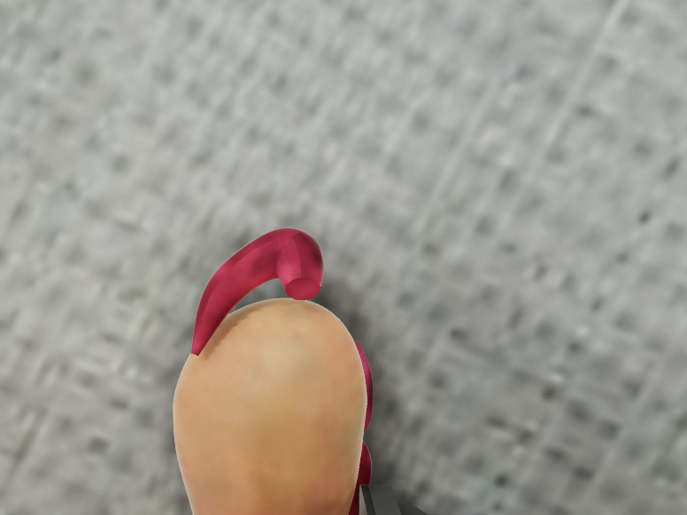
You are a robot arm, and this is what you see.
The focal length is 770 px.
the orange rubber chicken located at column 299, row 370 camera range ... 14.1 cm
point column 358, row 398 depth ... 14.9 cm
measured depth of point column 354, row 233 ... 17.4 cm
camera-to-point column 427, row 472 distance ... 17.7 cm
depth at point column 490, row 337 ... 17.6 cm
the orange rubber chicken located at column 299, row 370–point column 618, row 424 distance ... 8.2 cm
